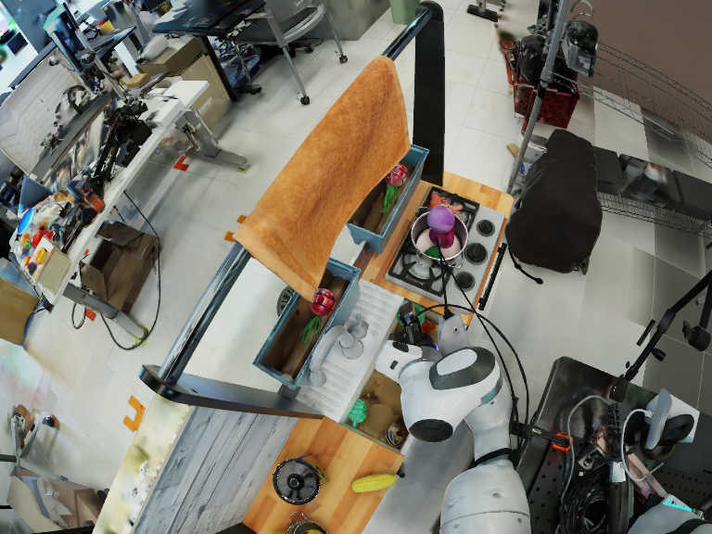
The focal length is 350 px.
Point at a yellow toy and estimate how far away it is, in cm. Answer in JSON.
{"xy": [371, 485], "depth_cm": 61.5}
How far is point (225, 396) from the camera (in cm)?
37.4
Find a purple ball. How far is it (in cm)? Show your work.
Location: (442, 224)
Endpoints: (431, 209), (450, 228)
Span in the image = sqrt((450 - 431)^2 + (228 - 209)^2) = 27 px
Actual span ≈ 6.0 cm
Distance = focal length * actual span / span in the image = 350 * 6.0 / 27 = 77.8 cm
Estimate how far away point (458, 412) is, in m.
0.486
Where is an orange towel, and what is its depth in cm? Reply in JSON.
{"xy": [360, 153], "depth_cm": 42.3}
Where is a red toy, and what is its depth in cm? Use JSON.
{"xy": [319, 304], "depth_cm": 65.5}
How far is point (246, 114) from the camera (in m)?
2.066
